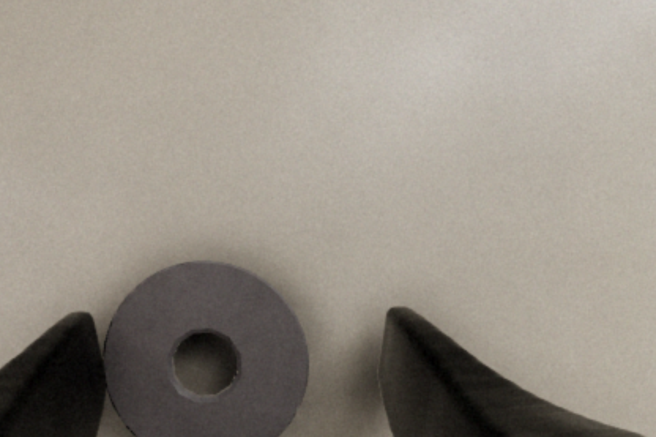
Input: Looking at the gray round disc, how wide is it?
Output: 1.8 inches
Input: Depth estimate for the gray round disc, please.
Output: 4.6 inches
